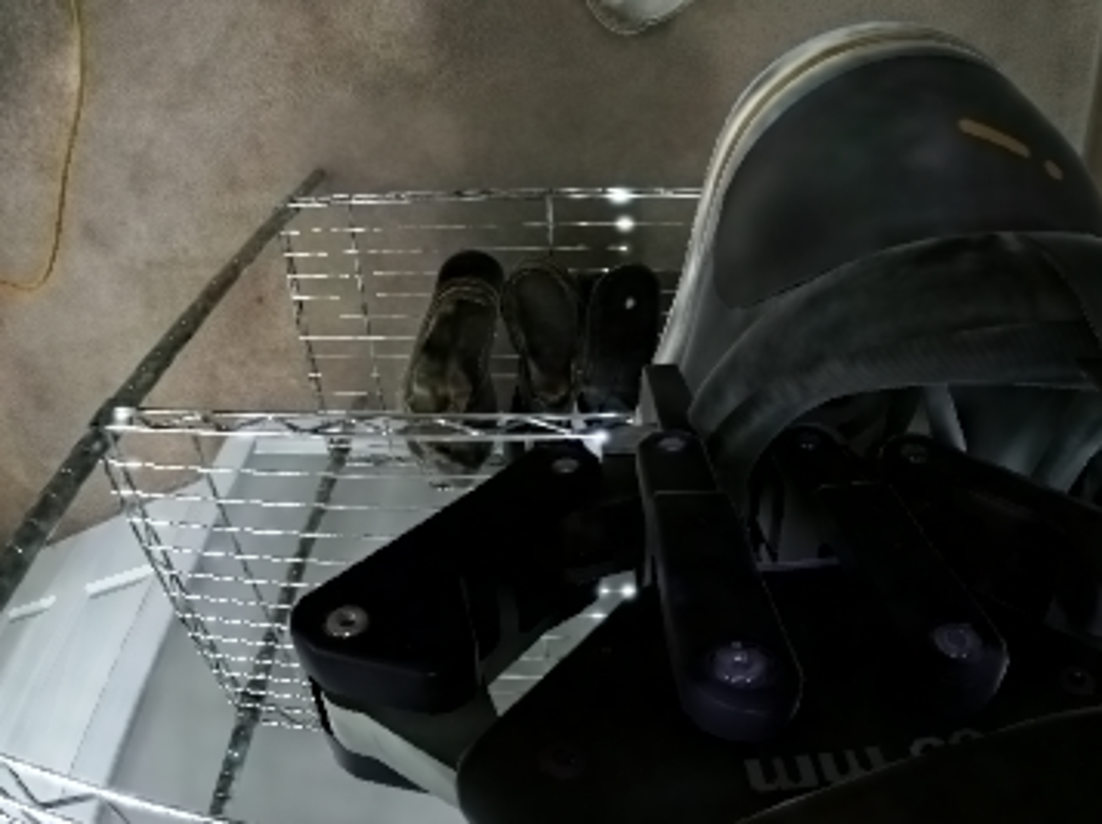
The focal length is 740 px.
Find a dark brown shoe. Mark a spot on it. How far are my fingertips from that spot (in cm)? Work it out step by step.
Where the fingertips would meet: pixel (694, 404), depth ≈ 17.2 cm
Dark brown shoe: pixel (554, 334), depth ≈ 91.4 cm
Ahead = object depth − fingertip depth = 91.4 − 17.2 = 74.2 cm
Right of the fingertips ≈ -8.7 cm
Down from the fingertips ≈ 0.4 cm
Distance = √(ahead² + right² + down²) = √(74.2² + (-8.7)² + 0.4²) = 74.7 cm
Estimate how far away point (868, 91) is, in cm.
11.7
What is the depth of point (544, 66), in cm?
90.2
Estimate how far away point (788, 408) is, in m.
0.112
